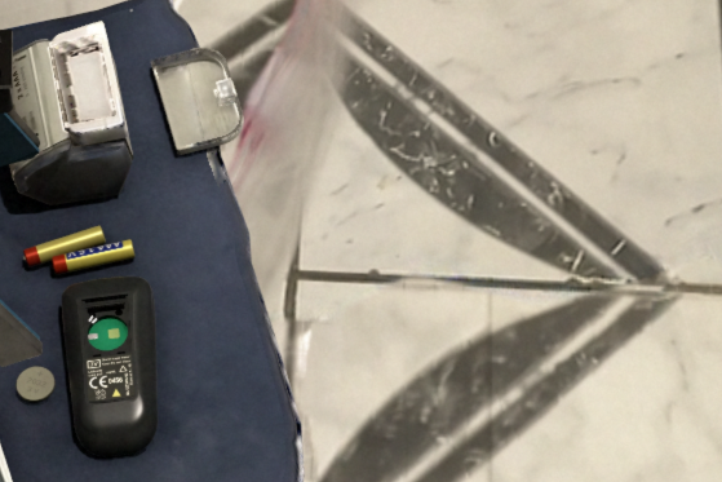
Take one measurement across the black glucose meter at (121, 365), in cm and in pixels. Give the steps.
True span ~ 4.4 cm
Edges: (68, 369), (156, 363)
Span in the image = sqrt((156 - 68)**2 + (369 - 363)**2) = 88 px
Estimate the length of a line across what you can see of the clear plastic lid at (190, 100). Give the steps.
True span ~ 4.0 cm
Edges: (164, 108), (234, 87)
Span in the image = sqrt((234 - 164)**2 + (108 - 87)**2) = 73 px
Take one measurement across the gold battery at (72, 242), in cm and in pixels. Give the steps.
True span ~ 4.4 cm
Edges: (23, 259), (103, 233)
Span in the image = sqrt((103 - 23)**2 + (259 - 233)**2) = 84 px
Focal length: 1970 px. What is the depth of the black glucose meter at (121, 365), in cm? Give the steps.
Depth = focal length * true span / span in the image = 1970 * 4.4 / 88 = 98.5 cm
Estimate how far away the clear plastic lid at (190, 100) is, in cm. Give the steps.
Depth = focal length * true span / span in the image = 1970 * 4.0 / 73 = 107.9 cm
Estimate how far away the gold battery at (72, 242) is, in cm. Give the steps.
Depth = focal length * true span / span in the image = 1970 * 4.4 / 84 = 103.2 cm
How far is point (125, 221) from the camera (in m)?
1.047
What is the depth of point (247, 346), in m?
1.006
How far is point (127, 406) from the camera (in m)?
0.973
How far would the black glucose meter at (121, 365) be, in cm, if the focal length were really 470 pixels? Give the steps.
Depth = focal length * true span / span in the image = 470 * 4.4 / 88 = 23.5 cm
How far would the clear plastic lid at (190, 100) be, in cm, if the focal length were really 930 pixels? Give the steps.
Depth = focal length * true span / span in the image = 930 * 4.0 / 73 = 51.0 cm
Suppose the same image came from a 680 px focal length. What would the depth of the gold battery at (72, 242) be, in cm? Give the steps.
Depth = focal length * true span / span in the image = 680 * 4.4 / 84 = 35.6 cm
